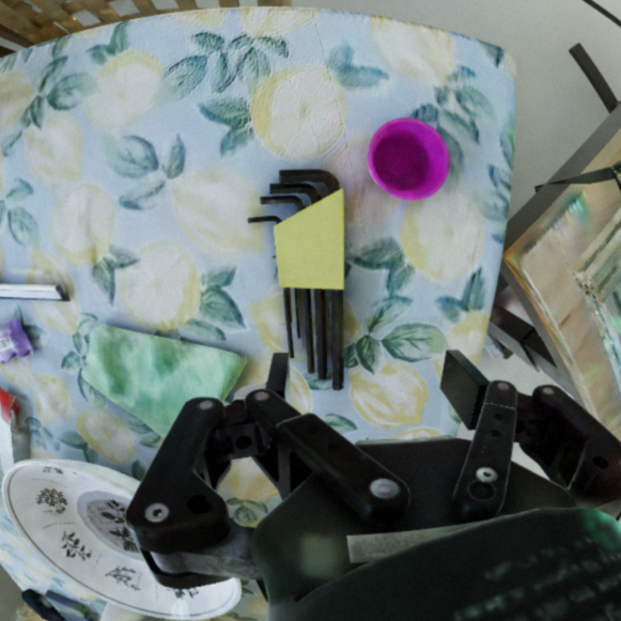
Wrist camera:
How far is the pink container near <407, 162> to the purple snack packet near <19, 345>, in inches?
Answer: around 16.3 inches
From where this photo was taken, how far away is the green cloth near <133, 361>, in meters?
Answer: around 0.289 meters
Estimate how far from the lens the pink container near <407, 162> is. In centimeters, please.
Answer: around 25.2 centimeters
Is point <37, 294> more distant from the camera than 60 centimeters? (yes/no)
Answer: no
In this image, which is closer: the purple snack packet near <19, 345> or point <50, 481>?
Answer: the purple snack packet near <19, 345>
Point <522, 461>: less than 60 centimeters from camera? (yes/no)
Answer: no
